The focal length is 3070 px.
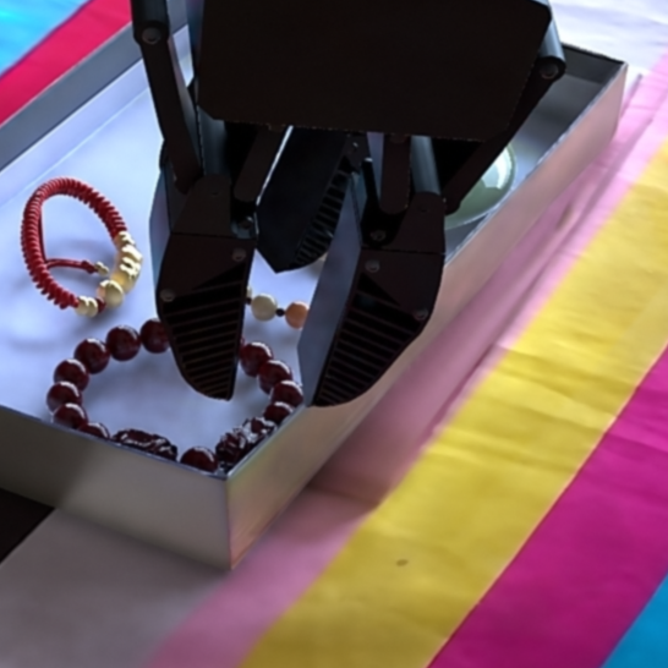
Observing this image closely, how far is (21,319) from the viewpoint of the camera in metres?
1.047

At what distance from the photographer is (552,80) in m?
0.739

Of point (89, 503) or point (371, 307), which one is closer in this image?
point (371, 307)

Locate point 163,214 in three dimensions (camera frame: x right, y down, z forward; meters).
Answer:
(-0.043, -0.030, 0.769)

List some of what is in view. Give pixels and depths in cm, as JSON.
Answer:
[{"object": "red cord bracelet", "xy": [33, 234], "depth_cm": 104.7}]

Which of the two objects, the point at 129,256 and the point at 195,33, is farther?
the point at 129,256

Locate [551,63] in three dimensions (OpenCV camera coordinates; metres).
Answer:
(0.052, -0.065, 0.735)

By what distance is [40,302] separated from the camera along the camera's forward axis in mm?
1055

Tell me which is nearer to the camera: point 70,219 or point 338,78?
point 338,78

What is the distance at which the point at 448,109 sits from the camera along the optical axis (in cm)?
72.3

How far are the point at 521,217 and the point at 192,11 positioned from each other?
37.8 cm

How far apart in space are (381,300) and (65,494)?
21.1 cm

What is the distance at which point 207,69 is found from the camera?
707mm

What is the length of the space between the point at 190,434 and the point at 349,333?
0.215 metres

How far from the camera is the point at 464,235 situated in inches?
43.16

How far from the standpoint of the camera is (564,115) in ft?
3.820

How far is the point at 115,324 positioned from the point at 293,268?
63mm

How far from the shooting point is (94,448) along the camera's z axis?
3.081 feet
